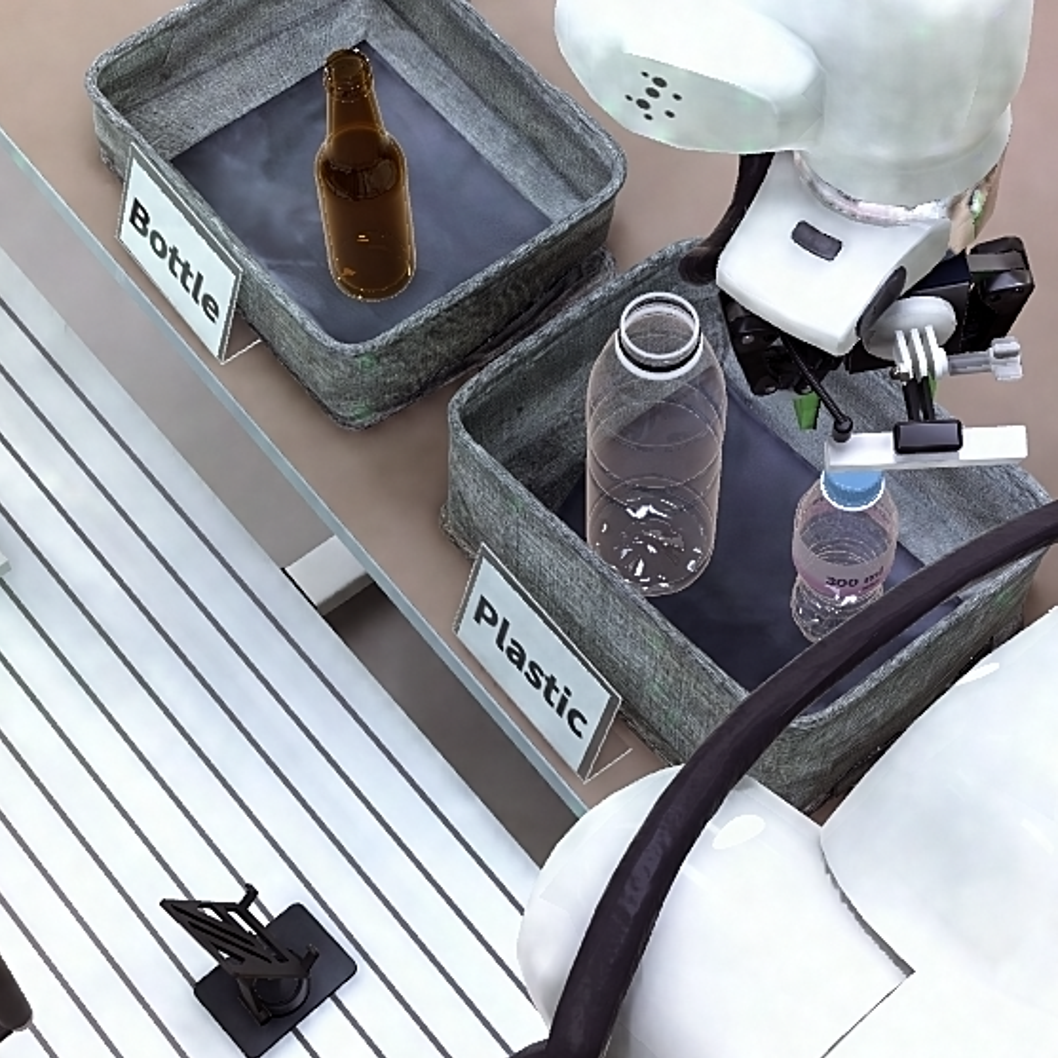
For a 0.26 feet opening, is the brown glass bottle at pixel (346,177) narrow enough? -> yes
